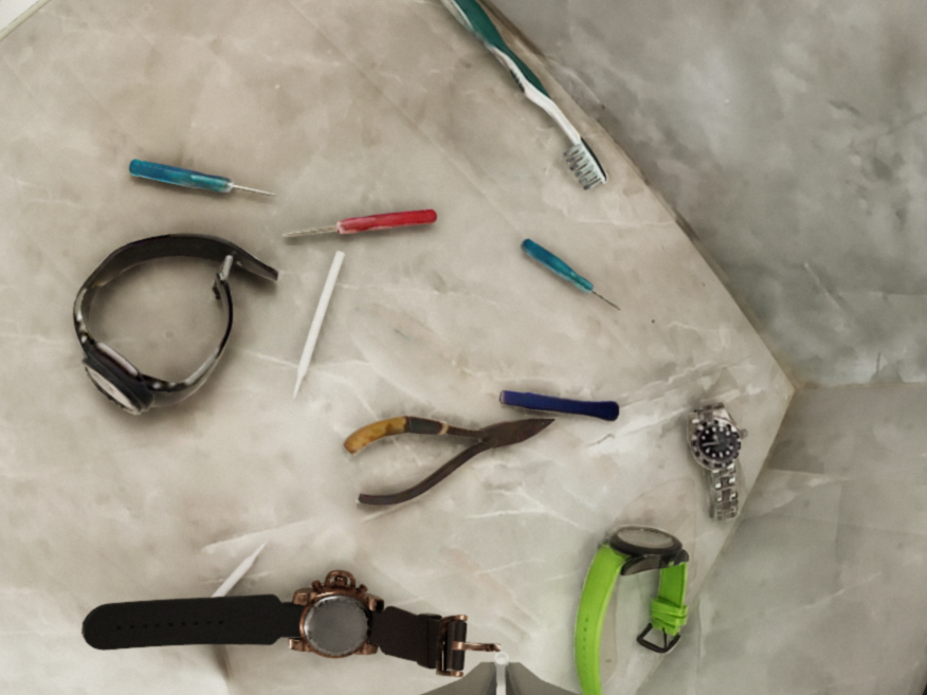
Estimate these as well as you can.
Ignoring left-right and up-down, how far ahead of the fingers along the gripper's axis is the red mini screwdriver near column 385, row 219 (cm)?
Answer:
Around 10.7 centimeters.
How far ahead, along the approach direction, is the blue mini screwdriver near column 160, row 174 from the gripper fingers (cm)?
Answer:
Around 5.3 centimeters.
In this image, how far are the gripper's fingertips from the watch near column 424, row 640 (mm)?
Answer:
Around 87 millimeters.
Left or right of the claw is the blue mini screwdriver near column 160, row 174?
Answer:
Left.
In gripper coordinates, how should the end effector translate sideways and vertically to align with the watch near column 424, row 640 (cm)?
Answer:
Left: 3.6 centimeters / down: 2.6 centimeters.
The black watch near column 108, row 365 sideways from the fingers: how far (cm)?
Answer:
Left: 15.8 centimeters.
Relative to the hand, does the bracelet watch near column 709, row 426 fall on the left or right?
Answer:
Right.
